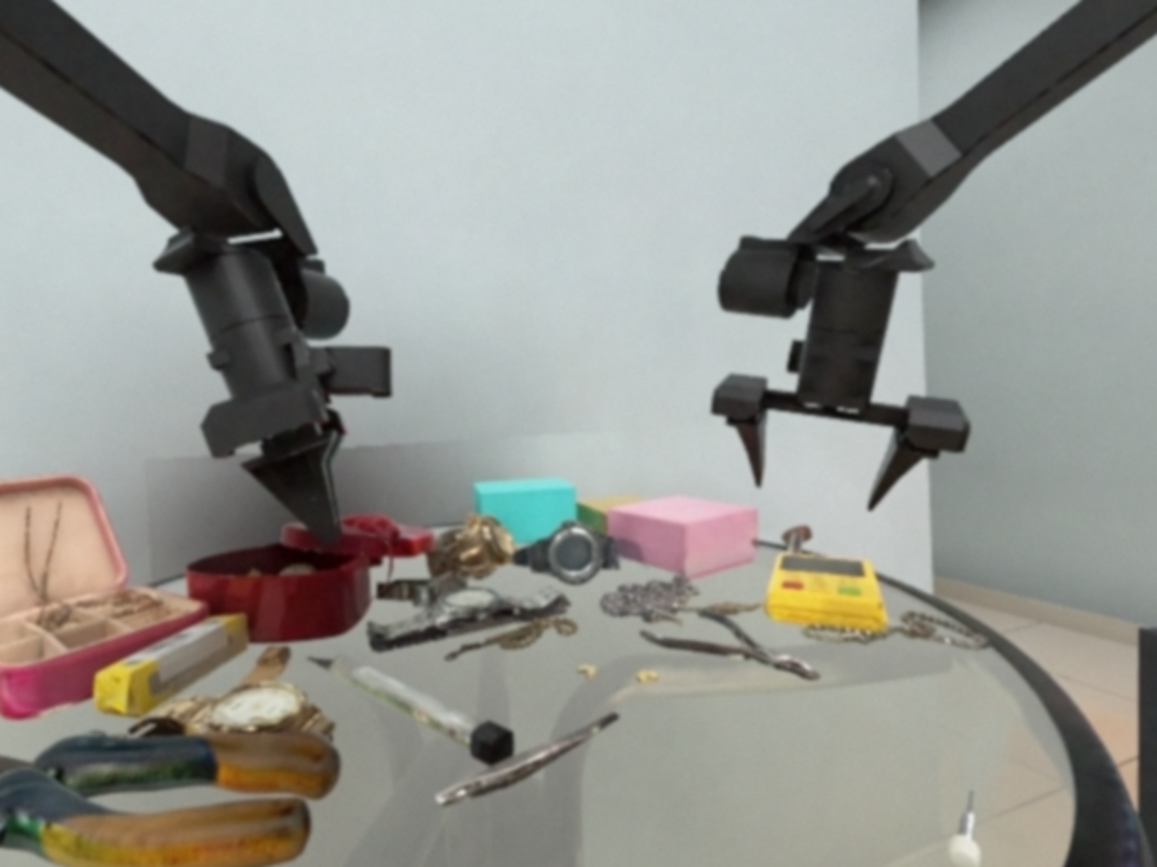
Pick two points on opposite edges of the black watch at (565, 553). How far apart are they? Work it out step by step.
Real size ≈ 4.9 cm
Edges: (555, 528), (577, 584)
Size in the image = √((577 - 555)² + (584 - 528)²) = 60 px
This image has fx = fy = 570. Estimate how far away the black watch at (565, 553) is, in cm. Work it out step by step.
Depth = focal length · real size / size in the image = 570 · 4.9 / 60 = 46.5 cm
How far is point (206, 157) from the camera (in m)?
0.344
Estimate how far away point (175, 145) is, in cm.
32.9
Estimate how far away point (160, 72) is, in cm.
64.0
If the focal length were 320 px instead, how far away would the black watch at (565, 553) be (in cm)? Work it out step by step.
Depth = focal length · real size / size in the image = 320 · 4.9 / 60 = 26.1 cm
